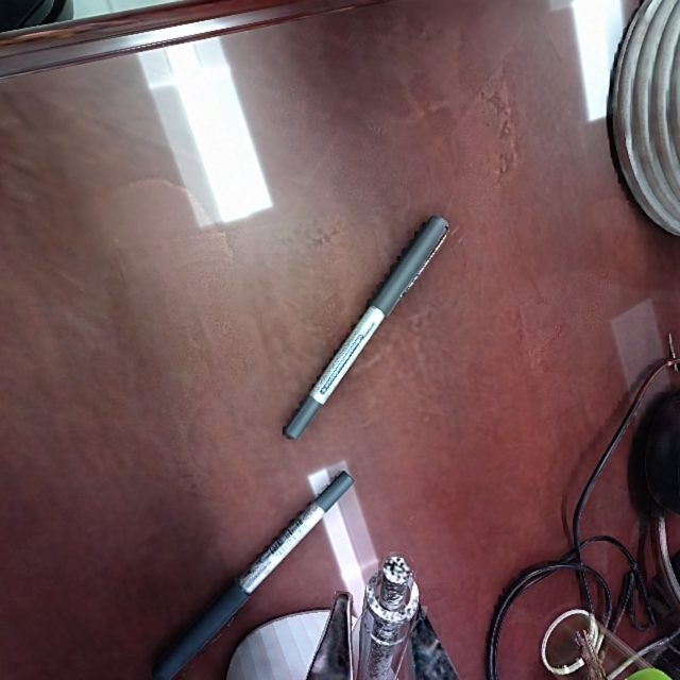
The black cable near (492,658) is at a depth of 347 mm.
The straight-line distance between the pen near (344,481) and the black cable near (492,658) is 176 mm.
Measured in 3D, the distance from the spot at pixel (151,447) to the spot at pixel (557,221) is 256 mm.
Looking through the camera, the pen near (344,481) is about 281 mm away.
From where the picture was taken, the spot at pixel (557,221) is about 314 mm away.
The spot at pixel (62,107) appears at a camera distance of 218 mm.
When the spot at pixel (111,454) and the spot at pixel (368,359) are compared by distance to the camera, the closer is the spot at pixel (111,454).
